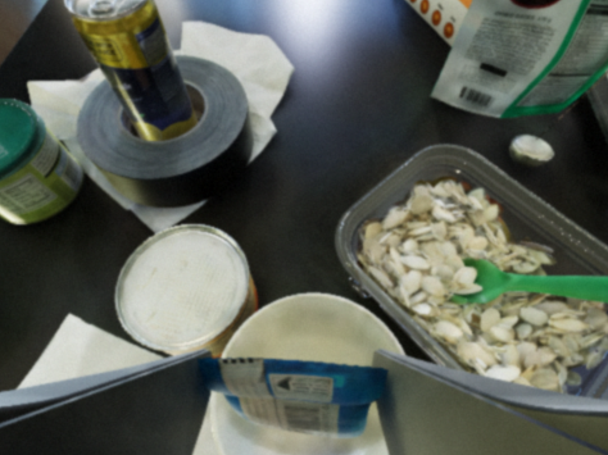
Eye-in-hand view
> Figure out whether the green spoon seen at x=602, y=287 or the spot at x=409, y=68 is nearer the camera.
the green spoon seen at x=602, y=287
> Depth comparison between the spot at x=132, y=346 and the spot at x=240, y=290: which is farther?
the spot at x=132, y=346
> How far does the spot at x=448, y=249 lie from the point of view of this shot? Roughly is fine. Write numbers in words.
twenty-four centimetres
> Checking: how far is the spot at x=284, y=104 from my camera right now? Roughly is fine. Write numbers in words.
thirty-nine centimetres
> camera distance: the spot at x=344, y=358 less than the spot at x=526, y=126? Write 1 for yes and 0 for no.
1
